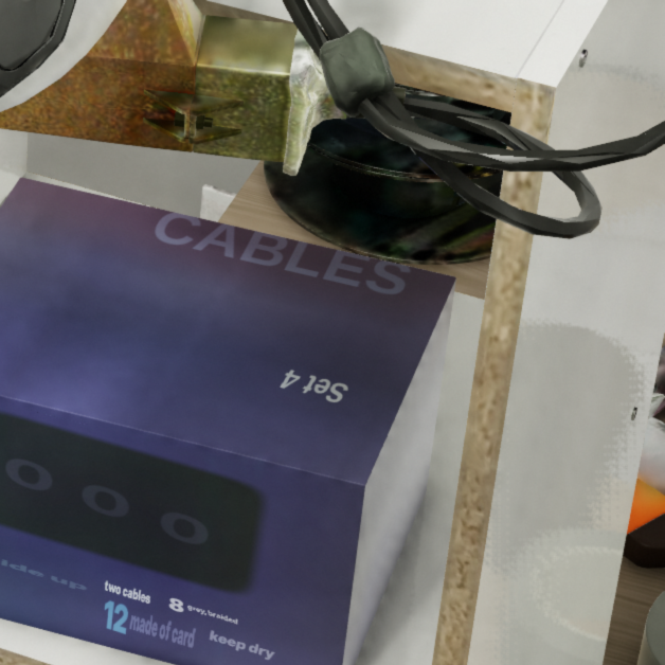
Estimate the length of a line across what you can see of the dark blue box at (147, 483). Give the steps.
Real size ≈ 16.9 cm
Edges: (110, 646), (208, 220)
Size in pixels = √((208 - 110)² + (646 - 220)²) = 437 px
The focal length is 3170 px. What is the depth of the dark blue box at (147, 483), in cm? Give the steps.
Depth = focal length · real size / size in pixels = 3170 · 16.9 / 437 = 122.6 cm
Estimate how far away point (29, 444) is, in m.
1.15
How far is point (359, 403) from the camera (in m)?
1.14
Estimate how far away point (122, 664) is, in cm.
118.2
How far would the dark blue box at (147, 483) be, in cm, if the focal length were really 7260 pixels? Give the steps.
Depth = focal length · real size / size in pixels = 7260 · 16.9 / 437 = 280.8 cm
